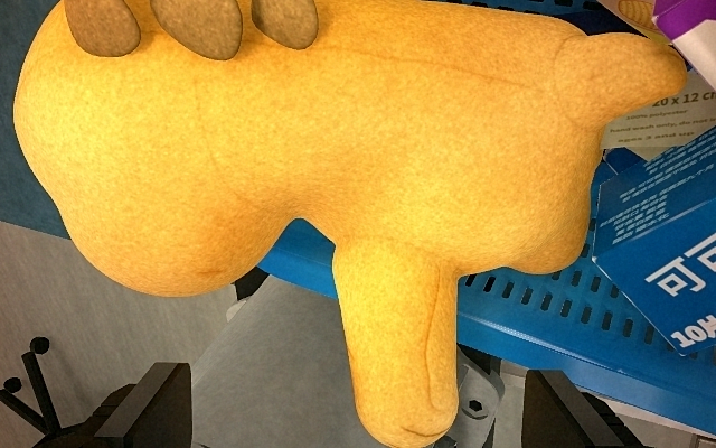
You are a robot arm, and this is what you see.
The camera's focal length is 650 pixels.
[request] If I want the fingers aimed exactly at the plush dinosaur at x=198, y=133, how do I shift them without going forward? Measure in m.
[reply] 0.044 left / 0.059 up
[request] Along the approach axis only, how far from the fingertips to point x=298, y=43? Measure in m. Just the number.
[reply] 0.044
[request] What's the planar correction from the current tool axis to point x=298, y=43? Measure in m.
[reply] 0.016 left / 0.084 up
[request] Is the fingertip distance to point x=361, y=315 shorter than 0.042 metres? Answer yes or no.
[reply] No.
